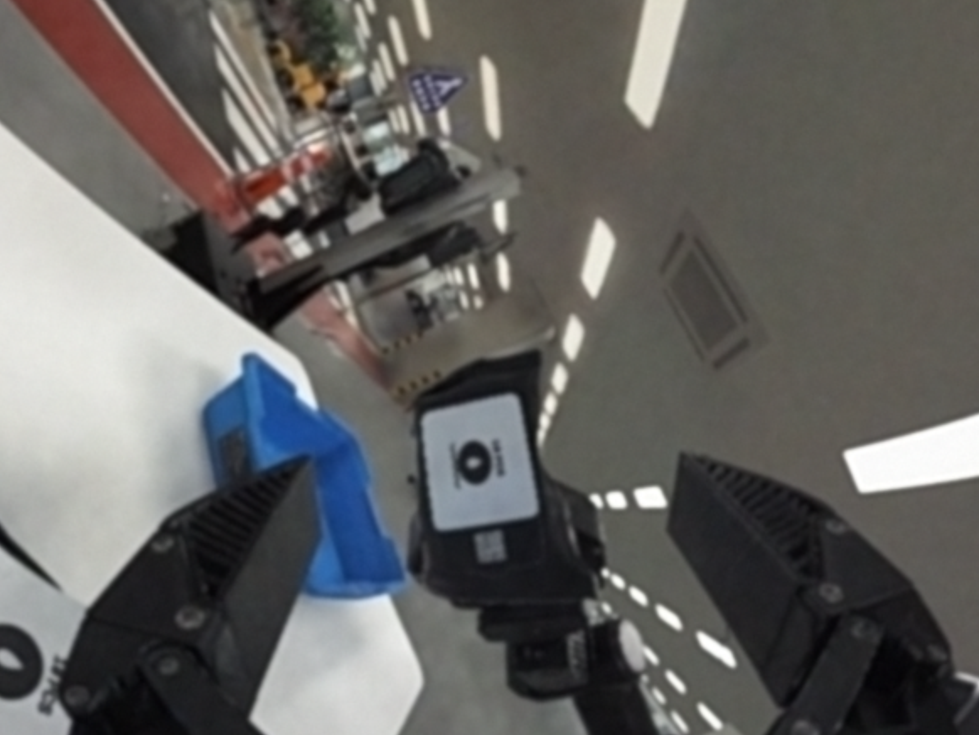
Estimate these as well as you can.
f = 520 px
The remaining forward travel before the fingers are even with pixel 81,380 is 14.8cm.
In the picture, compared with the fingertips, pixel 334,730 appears lower.
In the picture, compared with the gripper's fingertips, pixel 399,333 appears higher.
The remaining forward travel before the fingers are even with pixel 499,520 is 7.9cm.
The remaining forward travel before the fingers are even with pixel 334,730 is 15.6cm.
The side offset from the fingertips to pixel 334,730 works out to 13.1cm to the left.
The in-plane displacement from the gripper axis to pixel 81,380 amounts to 28.2cm to the left and 2.5cm down.
